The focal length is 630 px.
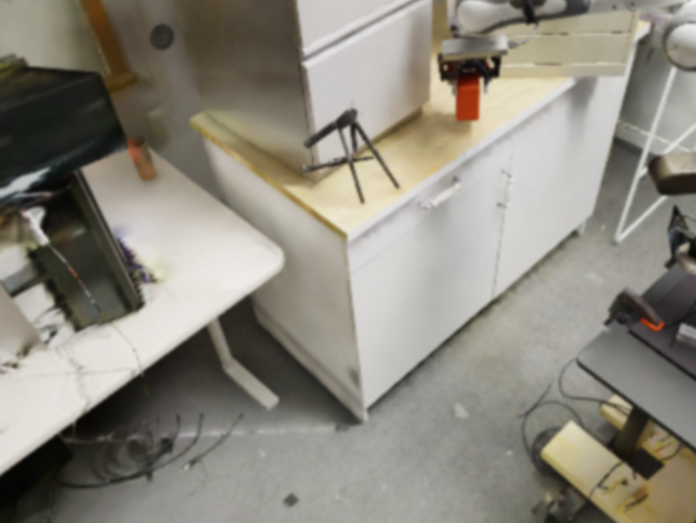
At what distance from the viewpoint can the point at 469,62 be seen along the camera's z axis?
1.390m

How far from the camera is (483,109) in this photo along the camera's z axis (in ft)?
5.293

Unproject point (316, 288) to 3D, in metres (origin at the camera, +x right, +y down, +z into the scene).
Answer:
(-0.085, 0.072, 1.694)

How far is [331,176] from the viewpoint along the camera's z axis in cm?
147.8

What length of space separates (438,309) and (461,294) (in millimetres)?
112

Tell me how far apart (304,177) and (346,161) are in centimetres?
18.2

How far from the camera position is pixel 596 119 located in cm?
199.2

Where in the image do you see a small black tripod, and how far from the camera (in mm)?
(351, 121), 1245 mm

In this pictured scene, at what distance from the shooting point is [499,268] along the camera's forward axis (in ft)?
6.820

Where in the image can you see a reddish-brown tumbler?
(139, 149)

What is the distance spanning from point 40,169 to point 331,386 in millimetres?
1193

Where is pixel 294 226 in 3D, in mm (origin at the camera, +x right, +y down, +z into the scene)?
(-134, -88, 1574)

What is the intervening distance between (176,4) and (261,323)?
119.9 centimetres

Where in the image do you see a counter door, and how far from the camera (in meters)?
[401,301], 1.728 meters

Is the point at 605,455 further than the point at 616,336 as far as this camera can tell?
Yes

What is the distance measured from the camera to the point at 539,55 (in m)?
1.645

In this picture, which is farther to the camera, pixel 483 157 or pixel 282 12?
pixel 483 157

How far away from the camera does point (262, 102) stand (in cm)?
142.8

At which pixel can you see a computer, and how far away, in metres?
(62,213), 1.224 metres

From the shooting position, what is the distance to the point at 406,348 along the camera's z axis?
6.266 feet

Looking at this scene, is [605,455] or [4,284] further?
[605,455]
